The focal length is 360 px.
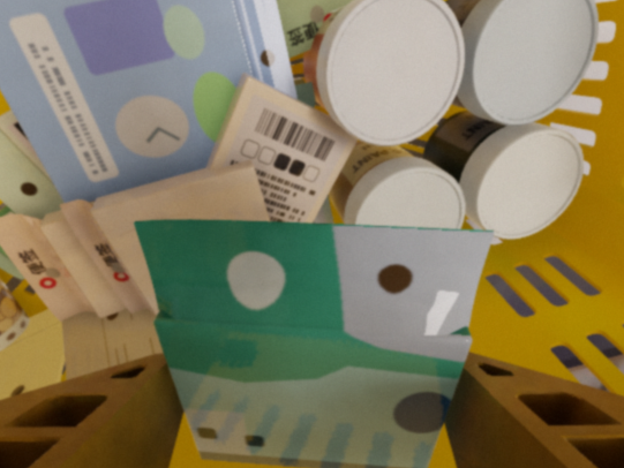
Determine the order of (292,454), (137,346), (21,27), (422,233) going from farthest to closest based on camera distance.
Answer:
(137,346) → (21,27) → (292,454) → (422,233)

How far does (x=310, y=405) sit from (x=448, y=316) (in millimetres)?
37

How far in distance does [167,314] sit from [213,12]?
0.392 feet

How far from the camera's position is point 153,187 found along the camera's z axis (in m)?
0.147

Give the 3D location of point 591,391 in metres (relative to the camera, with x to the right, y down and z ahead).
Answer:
(0.050, 0.028, 0.065)

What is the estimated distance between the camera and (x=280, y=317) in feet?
0.228

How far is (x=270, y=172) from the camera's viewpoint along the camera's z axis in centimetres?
15.9

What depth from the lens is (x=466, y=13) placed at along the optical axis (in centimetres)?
14.8

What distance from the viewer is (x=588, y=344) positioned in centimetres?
14.6

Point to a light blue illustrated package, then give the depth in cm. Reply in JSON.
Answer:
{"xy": [163, 93], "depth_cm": 14.4}

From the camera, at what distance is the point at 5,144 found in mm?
149

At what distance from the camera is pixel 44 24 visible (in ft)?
0.417

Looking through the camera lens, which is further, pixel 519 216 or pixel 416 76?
pixel 519 216

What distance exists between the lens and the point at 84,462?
53mm

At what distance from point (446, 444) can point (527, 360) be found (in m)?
0.049

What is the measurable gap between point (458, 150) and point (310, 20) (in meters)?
0.093

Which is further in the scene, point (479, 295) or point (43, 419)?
point (479, 295)

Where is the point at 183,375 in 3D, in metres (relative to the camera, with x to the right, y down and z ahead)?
(-0.028, 0.031, 0.079)

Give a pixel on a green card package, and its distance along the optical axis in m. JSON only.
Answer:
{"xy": [380, 372], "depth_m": 0.074}
